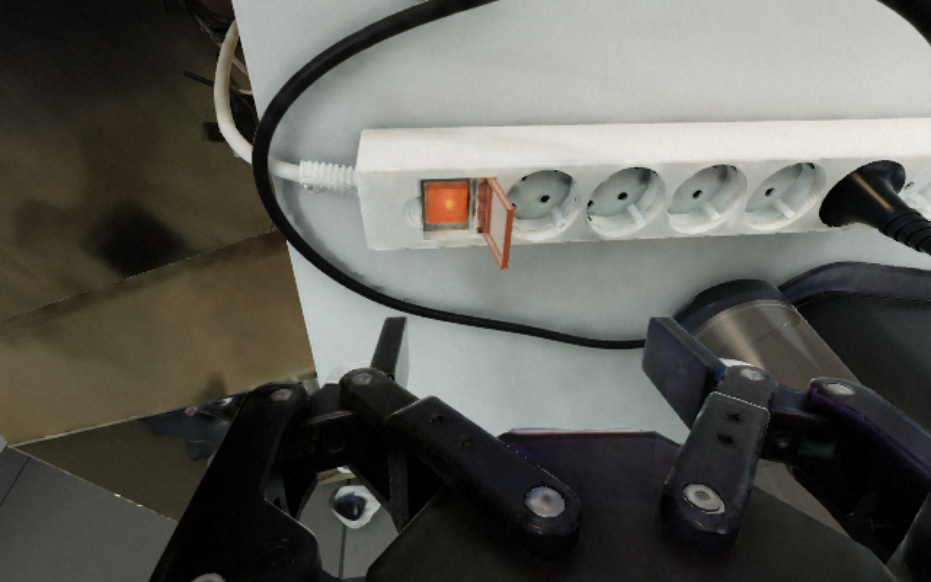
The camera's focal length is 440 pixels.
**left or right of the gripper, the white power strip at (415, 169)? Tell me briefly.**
Left, as far as I can tell.

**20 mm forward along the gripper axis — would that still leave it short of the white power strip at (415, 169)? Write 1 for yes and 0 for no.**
1

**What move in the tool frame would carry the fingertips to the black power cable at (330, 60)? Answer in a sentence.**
Move the gripper 75 mm to the left, 97 mm up and 50 mm forward.

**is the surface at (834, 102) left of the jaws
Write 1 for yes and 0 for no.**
0

